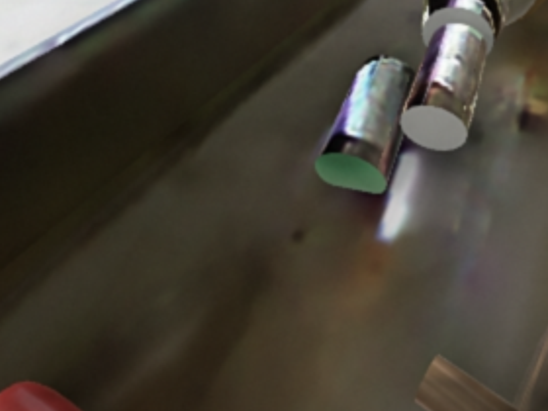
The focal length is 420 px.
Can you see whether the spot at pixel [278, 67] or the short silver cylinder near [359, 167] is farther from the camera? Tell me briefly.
The spot at pixel [278, 67] is deeper.
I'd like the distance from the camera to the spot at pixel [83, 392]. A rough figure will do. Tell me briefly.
Around 5 inches.
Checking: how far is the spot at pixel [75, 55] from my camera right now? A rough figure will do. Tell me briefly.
Looks like 5 inches.
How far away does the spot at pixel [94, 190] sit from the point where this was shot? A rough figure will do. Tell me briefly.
It's about 6 inches away.
